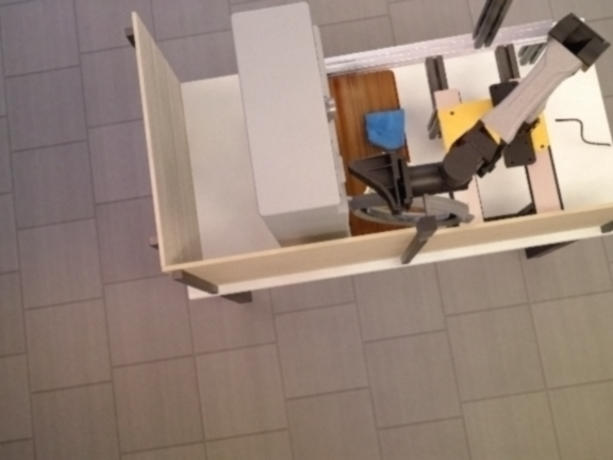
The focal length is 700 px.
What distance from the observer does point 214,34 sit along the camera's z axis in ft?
8.922

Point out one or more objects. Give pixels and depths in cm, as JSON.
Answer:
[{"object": "blue cloth", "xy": [393, 137], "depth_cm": 170.5}, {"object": "washing machine", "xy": [288, 93], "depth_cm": 123.8}]

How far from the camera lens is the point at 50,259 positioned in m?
2.610

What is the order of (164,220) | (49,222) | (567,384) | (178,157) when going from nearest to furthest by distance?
(164,220), (178,157), (567,384), (49,222)

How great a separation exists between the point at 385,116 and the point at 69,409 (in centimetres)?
161.4

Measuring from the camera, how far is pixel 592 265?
8.208 feet

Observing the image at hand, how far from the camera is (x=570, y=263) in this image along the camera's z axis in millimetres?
2507

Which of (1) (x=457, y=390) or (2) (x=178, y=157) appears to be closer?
(2) (x=178, y=157)

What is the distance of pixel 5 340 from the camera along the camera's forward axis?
2570mm

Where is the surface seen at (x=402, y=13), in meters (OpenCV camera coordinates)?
(0.373, -0.837, 2.693)

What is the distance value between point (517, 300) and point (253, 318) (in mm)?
952

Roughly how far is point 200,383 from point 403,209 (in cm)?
151.1

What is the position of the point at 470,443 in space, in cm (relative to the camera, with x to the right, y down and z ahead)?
(57.3, 74.4, 242.6)

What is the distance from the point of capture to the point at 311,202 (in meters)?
1.204

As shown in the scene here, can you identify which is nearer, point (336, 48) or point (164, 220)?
point (164, 220)

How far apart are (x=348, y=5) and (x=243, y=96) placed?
1.622m

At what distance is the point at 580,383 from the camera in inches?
96.01

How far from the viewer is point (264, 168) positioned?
1.218m
